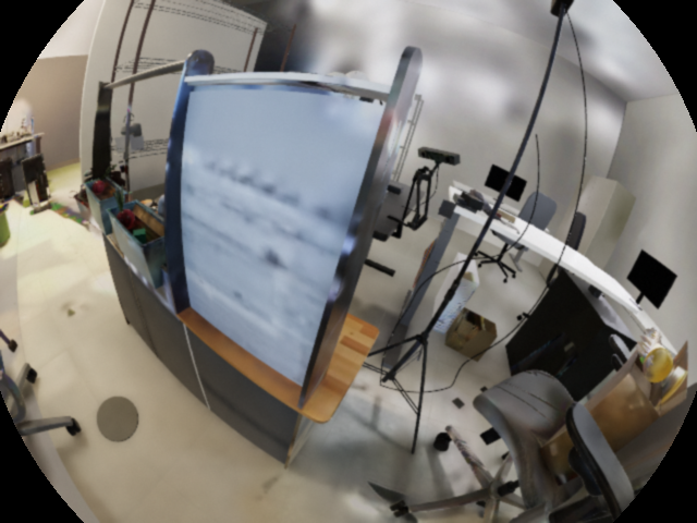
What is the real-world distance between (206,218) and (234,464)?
2.747 feet

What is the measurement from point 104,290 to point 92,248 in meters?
0.58

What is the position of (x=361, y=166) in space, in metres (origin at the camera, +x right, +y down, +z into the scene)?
(0.012, -0.093, 0.237)

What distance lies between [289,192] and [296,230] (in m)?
0.05

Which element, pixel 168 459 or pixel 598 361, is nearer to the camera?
pixel 168 459

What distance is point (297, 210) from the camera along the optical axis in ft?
0.94

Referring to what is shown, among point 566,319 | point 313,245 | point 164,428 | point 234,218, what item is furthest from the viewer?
point 566,319

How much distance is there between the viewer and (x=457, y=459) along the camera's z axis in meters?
0.82

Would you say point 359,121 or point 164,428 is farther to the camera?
point 164,428

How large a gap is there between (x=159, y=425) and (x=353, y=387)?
2.807ft

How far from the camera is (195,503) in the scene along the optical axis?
0.45 metres

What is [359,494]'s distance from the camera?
64.8 cm

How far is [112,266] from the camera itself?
2.370 ft

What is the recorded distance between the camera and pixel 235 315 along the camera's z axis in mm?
427

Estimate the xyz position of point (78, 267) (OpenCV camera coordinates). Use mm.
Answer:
(-1817, 40, 1037)

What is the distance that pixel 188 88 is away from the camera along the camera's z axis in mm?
282

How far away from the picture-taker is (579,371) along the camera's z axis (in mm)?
837
